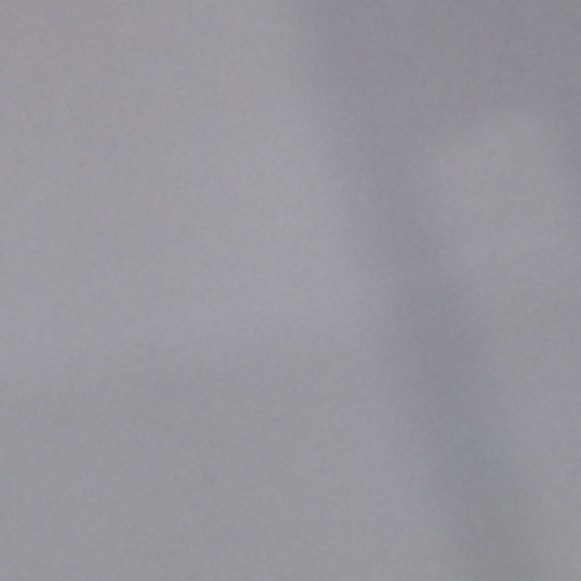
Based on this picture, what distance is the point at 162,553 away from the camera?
631 mm

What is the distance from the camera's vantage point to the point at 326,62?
646 mm

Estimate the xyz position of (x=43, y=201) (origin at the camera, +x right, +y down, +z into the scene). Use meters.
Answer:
(-0.047, -0.017, 0.641)

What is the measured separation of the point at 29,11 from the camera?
647mm

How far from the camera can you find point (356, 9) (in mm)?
648

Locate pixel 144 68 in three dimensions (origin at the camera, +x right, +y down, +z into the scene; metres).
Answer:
(-0.028, -0.043, 0.645)

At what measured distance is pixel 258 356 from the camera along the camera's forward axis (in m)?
0.637

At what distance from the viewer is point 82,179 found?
2.106 ft

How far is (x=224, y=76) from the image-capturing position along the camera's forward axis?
64.5 cm

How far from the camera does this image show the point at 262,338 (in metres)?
0.637

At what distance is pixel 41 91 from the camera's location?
0.644 meters

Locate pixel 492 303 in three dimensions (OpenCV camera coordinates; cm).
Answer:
(3.9, 0.3, 63.9)
